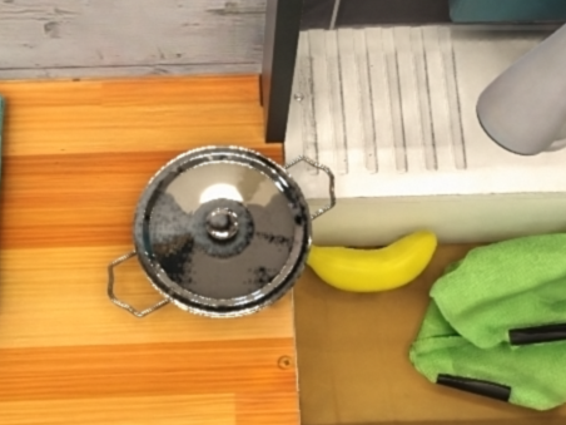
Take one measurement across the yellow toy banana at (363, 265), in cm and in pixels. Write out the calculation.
True span ≈ 8.1 cm
Edges: (315, 271), (431, 257)
Apparent span = √((431 - 315)² + (271 - 257)²) = 117 px
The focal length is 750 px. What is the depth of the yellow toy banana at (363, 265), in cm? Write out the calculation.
Distance from the camera = focal length · true span / apparent span = 750 · 8.1 / 117 = 51.9 cm
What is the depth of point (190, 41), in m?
0.442
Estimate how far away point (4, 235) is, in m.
0.449
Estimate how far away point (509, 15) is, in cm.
42.6
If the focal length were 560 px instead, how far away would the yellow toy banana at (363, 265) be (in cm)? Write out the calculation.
Distance from the camera = focal length · true span / apparent span = 560 · 8.1 / 117 = 38.8 cm
